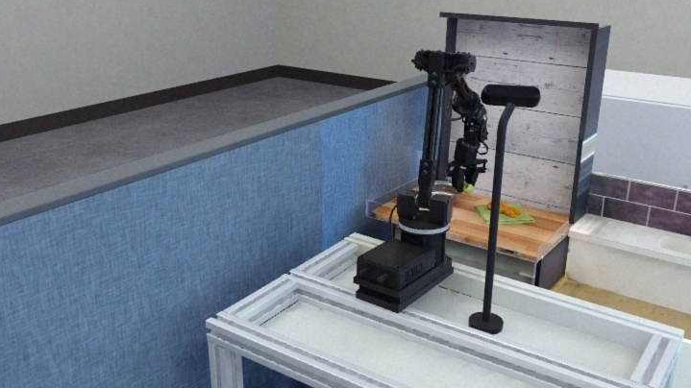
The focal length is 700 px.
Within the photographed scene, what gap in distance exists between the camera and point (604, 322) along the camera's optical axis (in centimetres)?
116.8

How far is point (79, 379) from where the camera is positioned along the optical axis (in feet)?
3.655

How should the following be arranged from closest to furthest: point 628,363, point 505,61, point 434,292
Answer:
1. point 628,363
2. point 434,292
3. point 505,61

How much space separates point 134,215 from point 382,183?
2.453ft

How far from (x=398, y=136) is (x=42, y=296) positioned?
38.38 inches

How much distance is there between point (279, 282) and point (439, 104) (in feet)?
1.432

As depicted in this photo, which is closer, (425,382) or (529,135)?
(425,382)

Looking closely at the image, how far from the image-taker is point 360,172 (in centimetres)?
164.9

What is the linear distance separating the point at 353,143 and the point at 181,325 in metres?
0.577

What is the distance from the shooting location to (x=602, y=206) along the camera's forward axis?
1563 mm

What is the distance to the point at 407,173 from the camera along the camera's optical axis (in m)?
1.828

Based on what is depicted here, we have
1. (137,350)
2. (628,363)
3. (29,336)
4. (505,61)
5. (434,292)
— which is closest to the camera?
(29,336)

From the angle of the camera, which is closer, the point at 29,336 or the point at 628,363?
the point at 29,336

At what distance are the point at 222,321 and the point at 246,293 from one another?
22.9 centimetres

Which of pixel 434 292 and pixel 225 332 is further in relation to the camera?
pixel 434 292

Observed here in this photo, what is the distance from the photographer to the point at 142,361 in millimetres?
1216

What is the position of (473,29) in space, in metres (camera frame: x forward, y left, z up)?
(1.588, -0.291, 0.376)

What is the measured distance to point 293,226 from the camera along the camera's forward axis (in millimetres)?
1483

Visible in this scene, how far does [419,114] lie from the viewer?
1816mm

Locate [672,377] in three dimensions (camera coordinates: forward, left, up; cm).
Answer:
(113.1, -53.1, -29.9)

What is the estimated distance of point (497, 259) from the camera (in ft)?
4.771

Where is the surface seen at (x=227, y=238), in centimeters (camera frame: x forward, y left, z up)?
(132.4, 22.5, -8.5)

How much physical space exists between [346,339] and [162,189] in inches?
15.73
